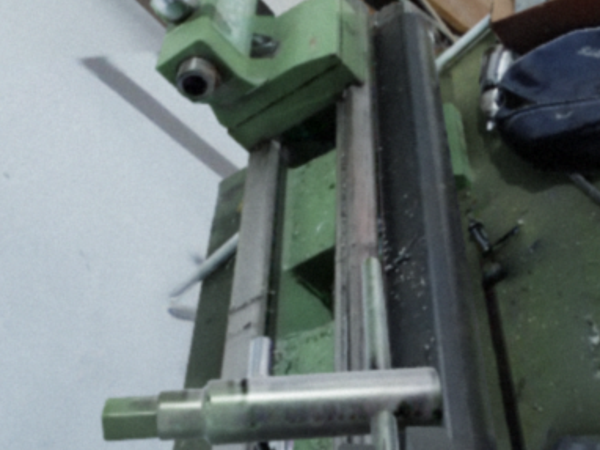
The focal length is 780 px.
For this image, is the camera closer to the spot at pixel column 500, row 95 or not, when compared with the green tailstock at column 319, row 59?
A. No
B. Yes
A
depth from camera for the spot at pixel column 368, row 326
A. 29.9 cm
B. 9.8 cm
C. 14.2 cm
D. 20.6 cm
D
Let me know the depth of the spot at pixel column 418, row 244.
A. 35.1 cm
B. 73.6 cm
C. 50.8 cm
C
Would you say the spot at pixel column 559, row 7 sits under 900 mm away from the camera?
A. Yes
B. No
A
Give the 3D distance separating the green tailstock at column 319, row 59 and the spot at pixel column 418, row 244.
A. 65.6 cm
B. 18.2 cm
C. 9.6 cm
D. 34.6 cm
B
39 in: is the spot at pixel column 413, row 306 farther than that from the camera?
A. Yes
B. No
B
